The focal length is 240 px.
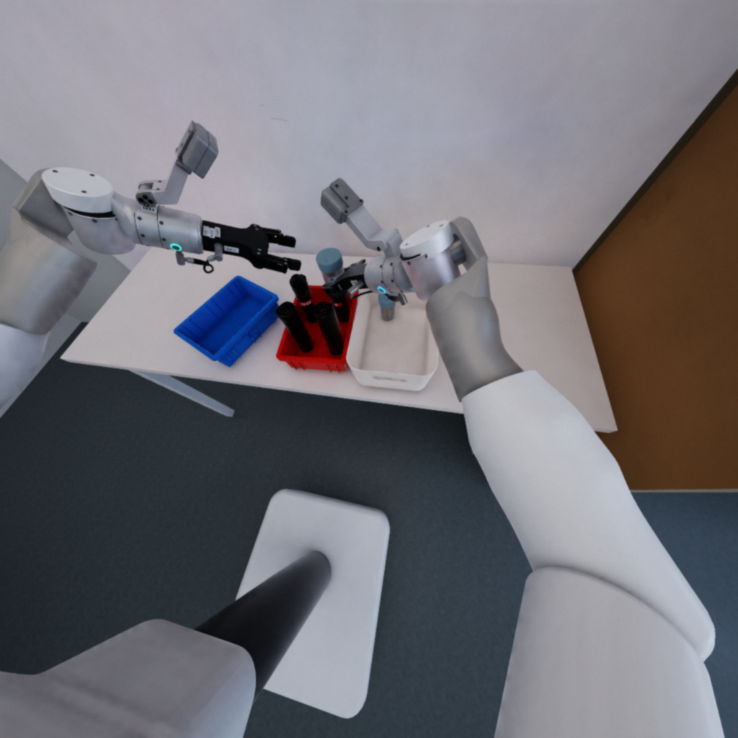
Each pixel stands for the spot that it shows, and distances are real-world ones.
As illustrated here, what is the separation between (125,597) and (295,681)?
91.0cm

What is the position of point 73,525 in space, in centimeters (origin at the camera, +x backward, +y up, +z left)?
(-120.1, -77.4, 146.1)

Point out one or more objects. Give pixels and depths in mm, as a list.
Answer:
- blue box (232, 335): 720 mm

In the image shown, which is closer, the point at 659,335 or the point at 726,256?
the point at 726,256

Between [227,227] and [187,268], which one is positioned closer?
[227,227]

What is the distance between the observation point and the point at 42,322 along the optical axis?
1.018ft

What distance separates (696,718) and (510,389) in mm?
168

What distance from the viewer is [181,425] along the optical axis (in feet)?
4.58

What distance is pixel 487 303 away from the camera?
0.781 ft

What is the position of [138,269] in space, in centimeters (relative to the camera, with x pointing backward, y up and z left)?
(-89.9, 36.9, 85.4)

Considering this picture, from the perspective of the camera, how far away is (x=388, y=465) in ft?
4.00

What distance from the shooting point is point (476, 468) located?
3.885 ft

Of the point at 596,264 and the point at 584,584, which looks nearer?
the point at 584,584

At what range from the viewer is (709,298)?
416 millimetres

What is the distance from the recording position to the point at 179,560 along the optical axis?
3.619 ft

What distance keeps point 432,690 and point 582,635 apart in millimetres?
1254

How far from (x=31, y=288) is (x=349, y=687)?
115.7 centimetres

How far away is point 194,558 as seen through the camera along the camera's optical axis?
110.1 cm
